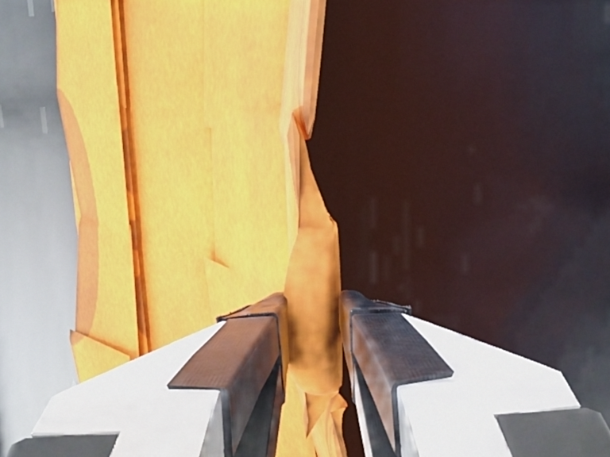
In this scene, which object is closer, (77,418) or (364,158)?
(77,418)

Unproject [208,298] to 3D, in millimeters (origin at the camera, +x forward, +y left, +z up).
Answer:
(339, 50, -37)

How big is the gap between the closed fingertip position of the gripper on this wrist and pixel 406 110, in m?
0.093

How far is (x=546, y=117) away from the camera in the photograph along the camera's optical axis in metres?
0.191

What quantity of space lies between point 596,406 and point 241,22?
0.651 ft

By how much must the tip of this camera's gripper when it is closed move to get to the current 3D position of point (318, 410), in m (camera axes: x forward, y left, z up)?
(0.015, -0.001, -0.033)

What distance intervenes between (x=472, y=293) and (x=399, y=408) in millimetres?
137

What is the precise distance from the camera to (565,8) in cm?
18.2

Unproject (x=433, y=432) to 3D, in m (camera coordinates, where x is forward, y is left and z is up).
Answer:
(0.084, -0.017, -0.027)

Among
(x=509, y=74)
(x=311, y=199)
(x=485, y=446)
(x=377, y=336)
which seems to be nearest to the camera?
(x=485, y=446)

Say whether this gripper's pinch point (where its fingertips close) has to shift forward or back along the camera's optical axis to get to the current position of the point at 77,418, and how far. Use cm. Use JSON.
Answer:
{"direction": "back", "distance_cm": 7.9}

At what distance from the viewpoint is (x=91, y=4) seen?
0.362 m

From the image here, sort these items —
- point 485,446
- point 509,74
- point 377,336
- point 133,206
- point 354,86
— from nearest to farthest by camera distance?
point 485,446
point 377,336
point 509,74
point 354,86
point 133,206

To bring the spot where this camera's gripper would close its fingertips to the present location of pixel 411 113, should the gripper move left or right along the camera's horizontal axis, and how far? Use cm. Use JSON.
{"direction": "right", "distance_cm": 3.5}

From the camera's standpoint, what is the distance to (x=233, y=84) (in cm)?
28.2

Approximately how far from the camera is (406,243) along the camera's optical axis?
24.1 centimetres

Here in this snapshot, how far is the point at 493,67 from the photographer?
0.662 ft

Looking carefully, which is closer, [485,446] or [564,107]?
[485,446]

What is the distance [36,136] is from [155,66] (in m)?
0.193

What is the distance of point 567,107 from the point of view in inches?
7.32

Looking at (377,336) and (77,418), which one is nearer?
(77,418)

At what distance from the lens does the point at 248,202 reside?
0.281 metres

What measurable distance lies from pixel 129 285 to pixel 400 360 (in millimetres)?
309

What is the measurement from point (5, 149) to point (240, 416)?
0.510 meters

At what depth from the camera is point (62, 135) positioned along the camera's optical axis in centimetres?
45.5

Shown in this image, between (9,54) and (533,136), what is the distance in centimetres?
43.6

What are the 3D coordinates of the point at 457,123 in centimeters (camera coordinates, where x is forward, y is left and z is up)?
(21.5, -5.1, 3.6)
